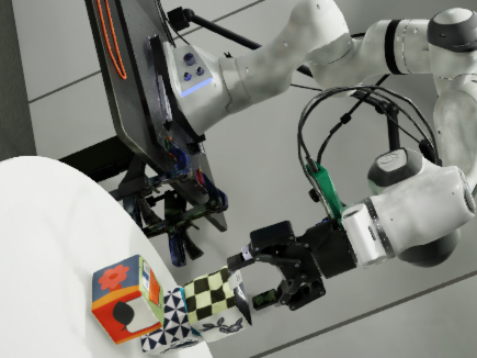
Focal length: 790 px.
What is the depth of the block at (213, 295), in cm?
122.8
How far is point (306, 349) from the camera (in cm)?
237.5
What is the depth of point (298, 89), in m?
2.78
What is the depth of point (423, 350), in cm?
228.1
